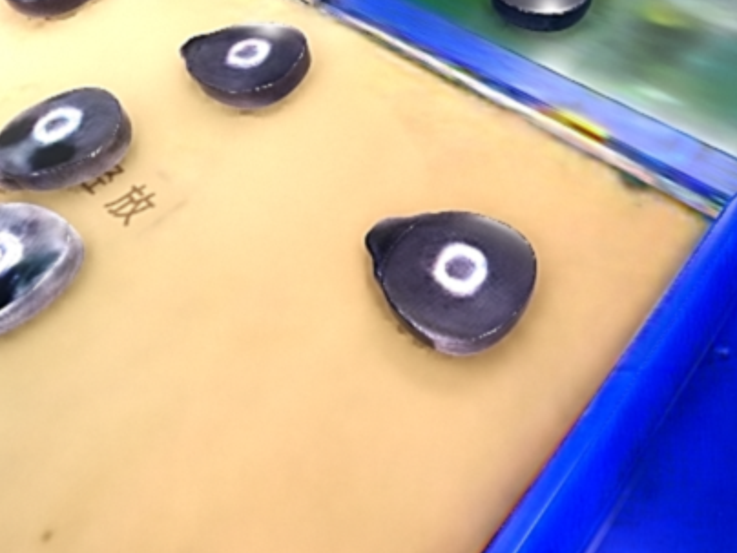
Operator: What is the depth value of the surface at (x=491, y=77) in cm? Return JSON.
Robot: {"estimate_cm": 34.7}
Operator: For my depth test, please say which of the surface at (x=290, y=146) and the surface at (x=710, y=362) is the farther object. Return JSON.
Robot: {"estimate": "surface at (x=290, y=146)"}
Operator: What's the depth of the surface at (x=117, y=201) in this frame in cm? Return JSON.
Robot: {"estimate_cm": 35.2}
